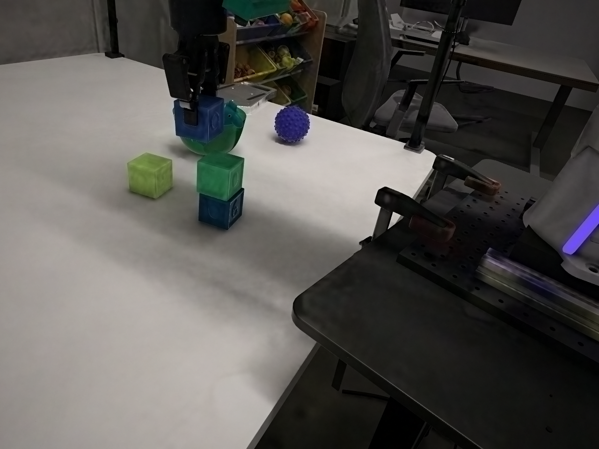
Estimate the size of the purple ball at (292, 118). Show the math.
Physical span ≈ 8.3 cm
Endpoints: (291, 141), (293, 105)
Span in pixels = sqrt((293 - 291)^2 + (141 - 105)^2) = 36 px
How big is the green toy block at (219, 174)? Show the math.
Physical span ≈ 7.7 cm
Endpoints: (197, 168), (242, 181)
Span in pixels = sqrt((242 - 197)^2 + (181 - 168)^2) = 47 px
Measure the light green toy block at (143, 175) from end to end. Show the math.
Physical span ≈ 7.4 cm
Endpoints: (128, 176), (172, 174)
Span in pixels = sqrt((172 - 128)^2 + (176 - 174)^2) = 44 px
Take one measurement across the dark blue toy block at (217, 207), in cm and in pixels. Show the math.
Physical span ≈ 7.4 cm
Endpoints: (198, 207), (242, 209)
Span in pixels = sqrt((242 - 198)^2 + (209 - 207)^2) = 44 px
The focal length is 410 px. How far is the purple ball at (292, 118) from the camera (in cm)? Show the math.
Depth = focal length * physical span / span in pixels = 410 * 8.3 / 36 = 94.5 cm
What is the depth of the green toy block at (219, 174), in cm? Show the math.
Depth = focal length * physical span / span in pixels = 410 * 7.7 / 47 = 67.2 cm
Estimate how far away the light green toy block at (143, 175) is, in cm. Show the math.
Depth = focal length * physical span / span in pixels = 410 * 7.4 / 44 = 69.0 cm
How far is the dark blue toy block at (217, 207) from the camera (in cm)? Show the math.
Depth = focal length * physical span / span in pixels = 410 * 7.4 / 44 = 69.0 cm
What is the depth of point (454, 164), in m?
0.64
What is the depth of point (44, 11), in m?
1.25
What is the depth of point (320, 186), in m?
0.84
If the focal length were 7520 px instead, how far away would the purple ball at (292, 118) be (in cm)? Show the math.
Depth = focal length * physical span / span in pixels = 7520 * 8.3 / 36 = 1733.8 cm
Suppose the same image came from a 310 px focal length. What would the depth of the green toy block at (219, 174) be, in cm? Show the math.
Depth = focal length * physical span / span in pixels = 310 * 7.7 / 47 = 50.8 cm
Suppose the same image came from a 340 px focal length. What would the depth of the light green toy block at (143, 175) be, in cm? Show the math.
Depth = focal length * physical span / span in pixels = 340 * 7.4 / 44 = 57.2 cm
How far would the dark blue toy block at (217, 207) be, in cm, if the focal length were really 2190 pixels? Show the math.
Depth = focal length * physical span / span in pixels = 2190 * 7.4 / 44 = 368.3 cm
